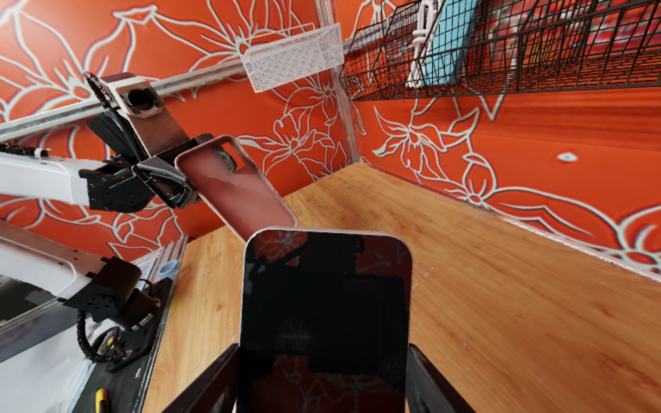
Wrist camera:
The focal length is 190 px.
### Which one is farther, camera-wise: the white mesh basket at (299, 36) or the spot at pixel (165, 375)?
That would be the white mesh basket at (299, 36).

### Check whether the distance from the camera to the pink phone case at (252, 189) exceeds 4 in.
Yes

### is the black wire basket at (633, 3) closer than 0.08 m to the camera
No

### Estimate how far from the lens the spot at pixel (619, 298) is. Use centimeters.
25 cm from the camera.

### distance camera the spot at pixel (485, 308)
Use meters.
Depth: 0.28 m.

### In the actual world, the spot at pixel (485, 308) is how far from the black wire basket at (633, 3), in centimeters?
32 cm or so.

